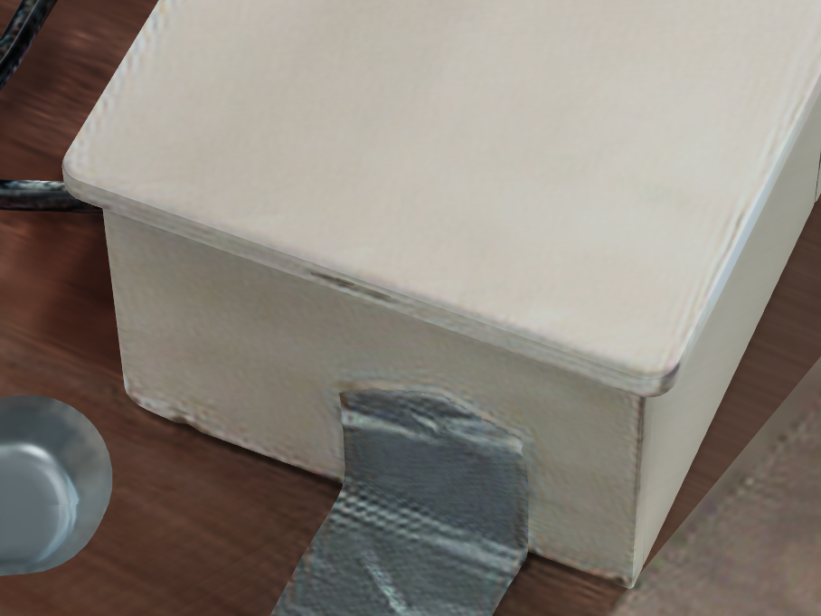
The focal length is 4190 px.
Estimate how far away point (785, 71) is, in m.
0.990
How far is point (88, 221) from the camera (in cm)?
109.1
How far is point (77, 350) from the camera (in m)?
1.067
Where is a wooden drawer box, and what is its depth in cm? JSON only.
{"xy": [451, 20], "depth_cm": 99.7}
